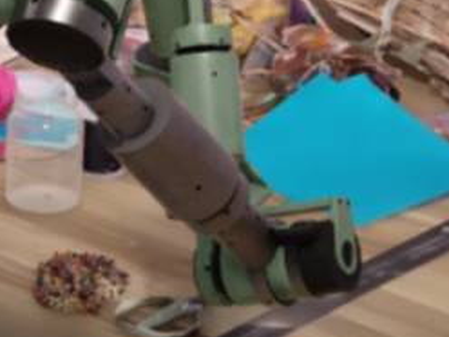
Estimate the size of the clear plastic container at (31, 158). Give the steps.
Actual size: about 13.4 cm
Opposite edges: (42, 213), (46, 85)
Size in the image = sqrt((46 - 42)^2 + (213 - 85)^2) = 128 px
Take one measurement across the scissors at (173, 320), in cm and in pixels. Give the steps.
Actual size: about 8.9 cm
Opposite edges: (114, 322), (206, 319)
Size in the image = sqrt((206 - 114)^2 + (322 - 319)^2) = 92 px
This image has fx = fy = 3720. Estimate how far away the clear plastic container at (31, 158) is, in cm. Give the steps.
Distance from the camera = focal length * actual size / size in the image = 3720 * 13.4 / 128 = 389.4 cm
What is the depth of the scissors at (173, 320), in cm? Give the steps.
Distance from the camera = focal length * actual size / size in the image = 3720 * 8.9 / 92 = 359.9 cm
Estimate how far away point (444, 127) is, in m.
4.07
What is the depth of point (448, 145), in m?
3.99
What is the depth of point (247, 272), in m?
3.27
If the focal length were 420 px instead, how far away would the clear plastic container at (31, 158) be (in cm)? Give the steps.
Distance from the camera = focal length * actual size / size in the image = 420 * 13.4 / 128 = 44.0 cm
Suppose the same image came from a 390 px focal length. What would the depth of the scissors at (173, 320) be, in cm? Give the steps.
Distance from the camera = focal length * actual size / size in the image = 390 * 8.9 / 92 = 37.7 cm
